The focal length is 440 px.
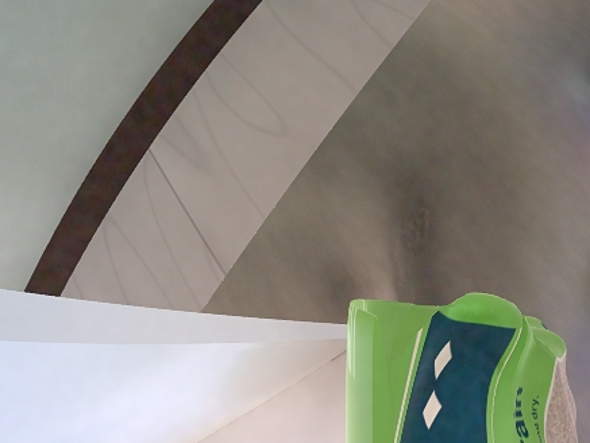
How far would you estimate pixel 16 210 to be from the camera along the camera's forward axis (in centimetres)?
62.3

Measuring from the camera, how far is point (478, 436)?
0.21 metres

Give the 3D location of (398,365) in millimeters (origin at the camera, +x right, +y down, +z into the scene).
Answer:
(42, 59, 170)

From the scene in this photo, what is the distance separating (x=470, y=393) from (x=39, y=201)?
2.284ft

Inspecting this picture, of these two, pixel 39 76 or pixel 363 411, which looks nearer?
pixel 363 411

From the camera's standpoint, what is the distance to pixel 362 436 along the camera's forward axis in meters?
0.07

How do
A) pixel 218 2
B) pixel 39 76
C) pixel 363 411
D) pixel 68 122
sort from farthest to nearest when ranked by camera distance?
pixel 218 2 > pixel 68 122 > pixel 39 76 > pixel 363 411

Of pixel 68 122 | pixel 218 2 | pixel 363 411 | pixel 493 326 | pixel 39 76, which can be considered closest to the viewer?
pixel 363 411

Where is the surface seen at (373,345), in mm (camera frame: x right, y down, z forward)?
(13, 20, 69)

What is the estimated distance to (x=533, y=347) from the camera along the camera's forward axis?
236 millimetres

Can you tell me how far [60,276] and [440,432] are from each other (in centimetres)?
76.7

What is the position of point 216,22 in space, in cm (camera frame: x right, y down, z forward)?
(-14.0, -35.4, 72.1)

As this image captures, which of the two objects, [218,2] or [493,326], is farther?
[218,2]

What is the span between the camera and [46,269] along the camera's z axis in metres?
0.72

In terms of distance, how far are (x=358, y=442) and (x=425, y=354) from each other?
0.386 ft

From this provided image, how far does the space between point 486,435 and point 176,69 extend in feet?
2.33

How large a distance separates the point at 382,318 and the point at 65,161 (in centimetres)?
66.3

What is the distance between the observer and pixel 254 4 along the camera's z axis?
75.9 centimetres

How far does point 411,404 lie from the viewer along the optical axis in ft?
0.59

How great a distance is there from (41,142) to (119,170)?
17.0cm

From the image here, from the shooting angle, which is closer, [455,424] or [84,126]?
[455,424]

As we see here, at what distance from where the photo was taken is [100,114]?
0.66m

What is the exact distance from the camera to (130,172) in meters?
0.77
